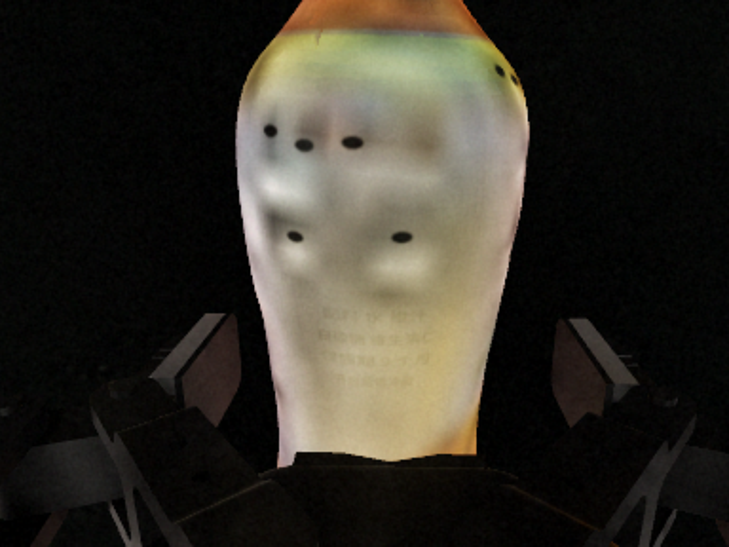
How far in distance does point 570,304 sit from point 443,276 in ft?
0.280

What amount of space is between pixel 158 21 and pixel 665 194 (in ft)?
0.515

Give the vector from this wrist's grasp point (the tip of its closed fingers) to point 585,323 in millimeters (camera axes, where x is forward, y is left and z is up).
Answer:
(-19, -47, 6)

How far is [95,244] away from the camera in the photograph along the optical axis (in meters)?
0.184

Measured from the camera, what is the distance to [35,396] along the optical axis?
0.107 metres

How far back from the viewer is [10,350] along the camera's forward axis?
0.199 metres

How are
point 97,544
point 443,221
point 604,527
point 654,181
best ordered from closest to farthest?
point 604,527, point 443,221, point 654,181, point 97,544

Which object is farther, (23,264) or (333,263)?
(23,264)

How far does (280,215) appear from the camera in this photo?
0.368 feet

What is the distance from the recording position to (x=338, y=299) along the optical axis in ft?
0.371

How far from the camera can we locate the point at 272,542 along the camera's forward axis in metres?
0.061

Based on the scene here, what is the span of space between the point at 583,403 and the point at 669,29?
10.7 centimetres

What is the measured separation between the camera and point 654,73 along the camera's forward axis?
6.04 inches

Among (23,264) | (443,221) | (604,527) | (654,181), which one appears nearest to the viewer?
(604,527)

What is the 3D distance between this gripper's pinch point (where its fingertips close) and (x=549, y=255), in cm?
5.9

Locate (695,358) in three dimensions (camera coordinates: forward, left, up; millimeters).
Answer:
(182, -113, -29)

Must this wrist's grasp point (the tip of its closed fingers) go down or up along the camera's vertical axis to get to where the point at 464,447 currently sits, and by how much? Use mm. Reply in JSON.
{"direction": "down", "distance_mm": 26}

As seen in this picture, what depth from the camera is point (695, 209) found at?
0.542ft

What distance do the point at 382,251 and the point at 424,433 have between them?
0.049 metres

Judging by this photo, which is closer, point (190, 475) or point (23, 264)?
point (190, 475)

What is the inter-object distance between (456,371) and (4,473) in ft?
0.281

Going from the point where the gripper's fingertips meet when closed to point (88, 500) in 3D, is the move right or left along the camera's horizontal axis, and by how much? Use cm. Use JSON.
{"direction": "left", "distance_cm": 6.0}

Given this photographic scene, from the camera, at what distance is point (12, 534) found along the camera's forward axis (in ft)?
0.329

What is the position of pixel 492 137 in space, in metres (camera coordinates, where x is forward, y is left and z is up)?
(0.106, -0.025, 0.026)

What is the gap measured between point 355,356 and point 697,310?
126 millimetres

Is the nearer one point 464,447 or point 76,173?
point 464,447

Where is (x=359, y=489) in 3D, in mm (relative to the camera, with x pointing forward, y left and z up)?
(81, 1, -31)
